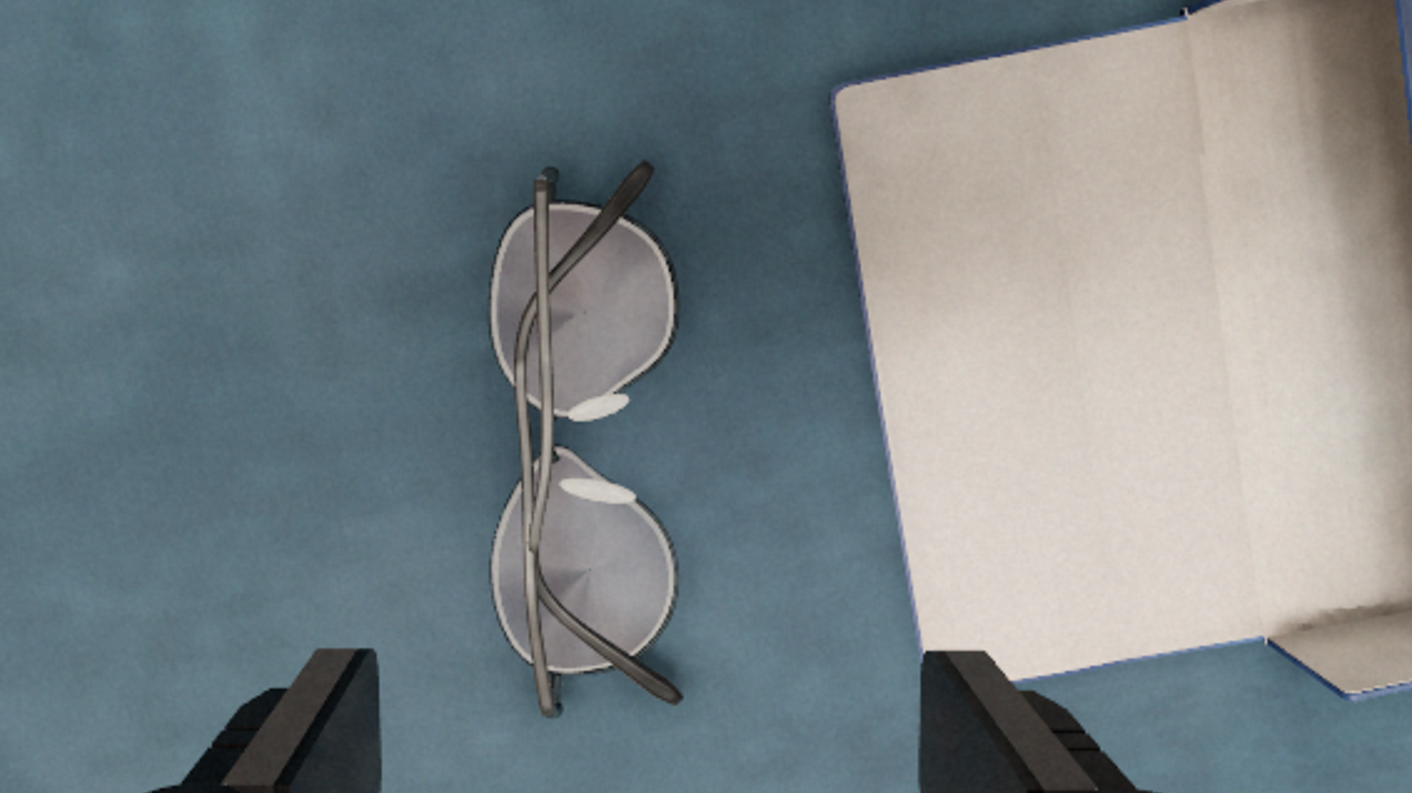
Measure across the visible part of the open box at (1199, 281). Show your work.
Actual size ≈ 15.6 cm
Endpoints: (1158, 20), (1256, 640)
Apparent size = sqrt((1256 - 1158)^2 + (640 - 20)^2) = 628 px
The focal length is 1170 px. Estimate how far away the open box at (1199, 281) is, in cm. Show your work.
Depth = focal length * actual size / apparent size = 1170 * 15.6 / 628 = 29.1 cm
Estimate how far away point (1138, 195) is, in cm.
28.2
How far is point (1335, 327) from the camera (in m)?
0.285
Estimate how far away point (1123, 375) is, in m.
0.287
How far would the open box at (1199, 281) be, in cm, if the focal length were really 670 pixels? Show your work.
Depth = focal length * actual size / apparent size = 670 * 15.6 / 628 = 16.6 cm
